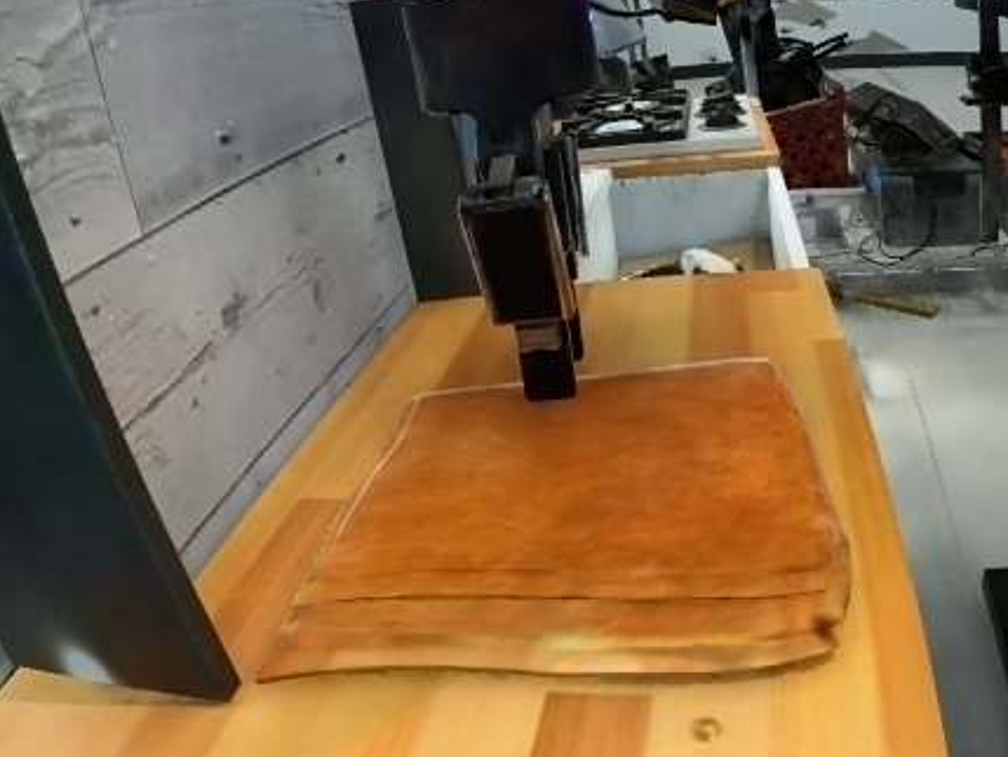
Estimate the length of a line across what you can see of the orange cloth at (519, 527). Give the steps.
True size: about 17.6 cm
Endpoints: (324, 540), (836, 508)
Size in pixels = sqrt((836 - 324)^2 + (540 - 508)^2) = 513 px
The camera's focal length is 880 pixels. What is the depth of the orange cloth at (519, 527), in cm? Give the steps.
Depth = focal length * true size / size in pixels = 880 * 17.6 / 513 = 30.2 cm
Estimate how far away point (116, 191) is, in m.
0.28
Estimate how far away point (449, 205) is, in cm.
51.2
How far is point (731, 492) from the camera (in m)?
0.28
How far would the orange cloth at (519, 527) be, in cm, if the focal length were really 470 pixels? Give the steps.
Depth = focal length * true size / size in pixels = 470 * 17.6 / 513 = 16.1 cm
